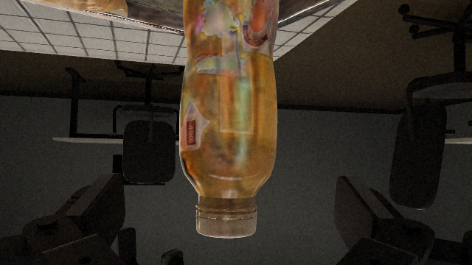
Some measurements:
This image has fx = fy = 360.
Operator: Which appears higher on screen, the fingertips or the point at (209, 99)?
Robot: The point at (209, 99) is higher in the picture.
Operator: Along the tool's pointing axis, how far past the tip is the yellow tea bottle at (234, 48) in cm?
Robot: Roughly 8.2cm.
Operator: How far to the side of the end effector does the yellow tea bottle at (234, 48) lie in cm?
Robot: Roughly 0.3cm to the right.
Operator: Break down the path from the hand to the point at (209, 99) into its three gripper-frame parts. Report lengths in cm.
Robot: It's 1.2cm to the left, 2.6cm up and 7.0cm forward.
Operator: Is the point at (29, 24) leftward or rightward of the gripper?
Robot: Left, no doubt.
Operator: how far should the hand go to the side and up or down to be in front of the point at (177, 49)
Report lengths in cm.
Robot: Shift 6.7cm to the left and 4.2cm up.
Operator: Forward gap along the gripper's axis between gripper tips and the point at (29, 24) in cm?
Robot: Approx. 25.8cm.
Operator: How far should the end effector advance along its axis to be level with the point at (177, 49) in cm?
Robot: Close to 33.0cm.
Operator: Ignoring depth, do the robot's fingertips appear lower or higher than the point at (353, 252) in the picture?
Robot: The robot's fingertips are higher in the picture.
